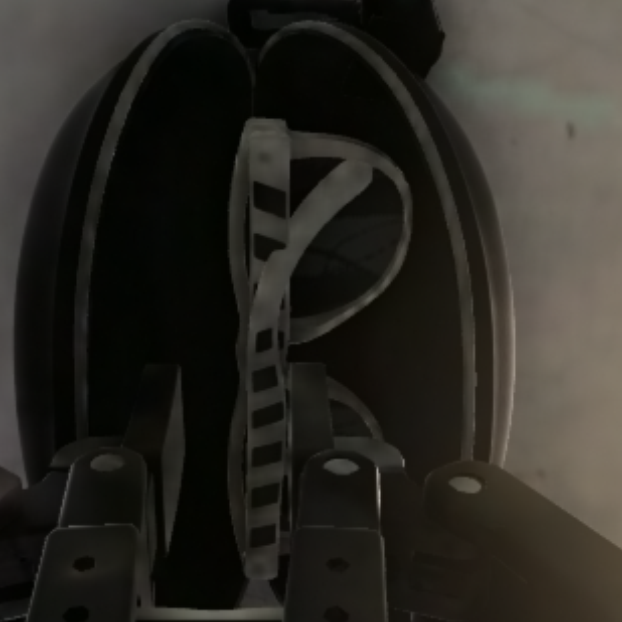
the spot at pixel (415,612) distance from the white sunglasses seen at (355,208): 0.098 meters
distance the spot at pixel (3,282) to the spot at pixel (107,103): 0.100 meters
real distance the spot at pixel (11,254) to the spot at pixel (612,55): 0.162 meters
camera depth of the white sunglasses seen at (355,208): 0.199 meters
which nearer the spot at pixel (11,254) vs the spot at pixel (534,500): the spot at pixel (534,500)
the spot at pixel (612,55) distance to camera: 0.197 meters
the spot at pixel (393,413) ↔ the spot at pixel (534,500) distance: 0.106 meters
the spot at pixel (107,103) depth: 0.155 meters
